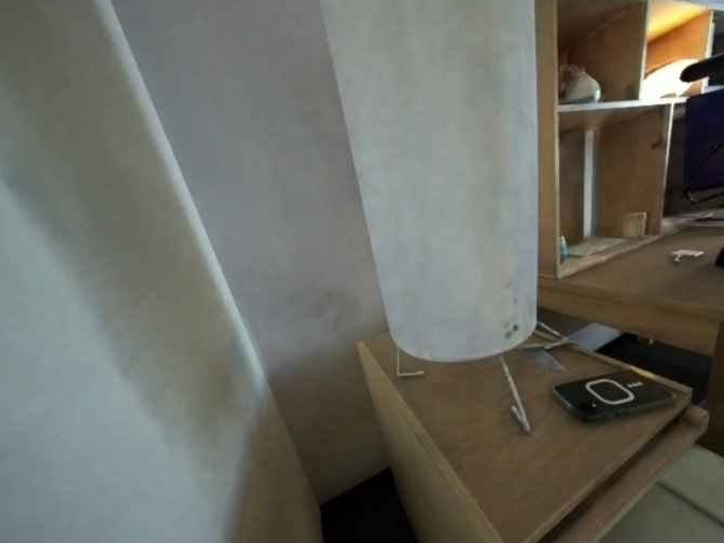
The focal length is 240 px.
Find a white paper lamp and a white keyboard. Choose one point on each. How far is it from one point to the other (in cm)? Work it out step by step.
White paper lamp: at (470, 75), depth ~ 27.6 cm
White keyboard: at (611, 242), depth ~ 96.3 cm
Gap in the image plane ~ 76.3 cm
Depth gap = 96.3 - 27.6 = 68.7 cm
Total distance = sqrt(gap in the image plane**2 + depth gap**2) = sqrt(76.3**2 + 68.7**2) = 102.7 cm
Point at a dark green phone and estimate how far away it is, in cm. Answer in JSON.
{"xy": [608, 391], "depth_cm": 38.5}
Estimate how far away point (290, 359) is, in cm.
77.5
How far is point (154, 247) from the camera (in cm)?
38.5
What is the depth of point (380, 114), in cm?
31.2
